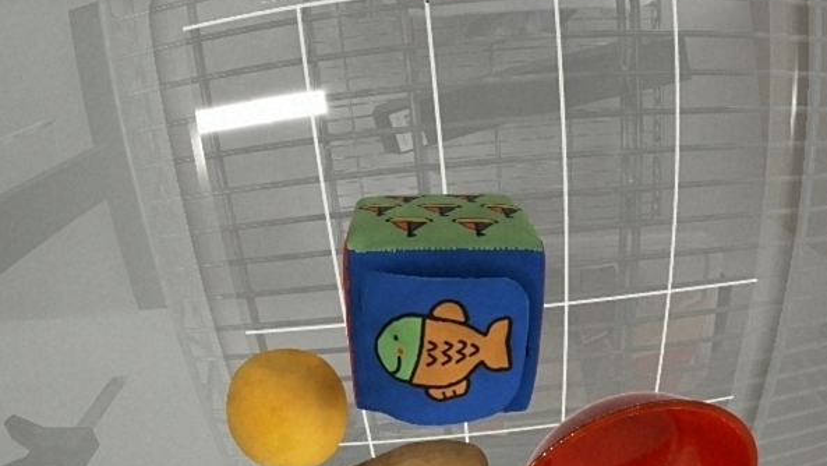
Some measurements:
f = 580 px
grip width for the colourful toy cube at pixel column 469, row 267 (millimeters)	77
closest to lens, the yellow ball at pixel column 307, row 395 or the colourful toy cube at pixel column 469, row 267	colourful toy cube
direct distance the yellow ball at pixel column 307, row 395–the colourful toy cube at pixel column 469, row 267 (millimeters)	115
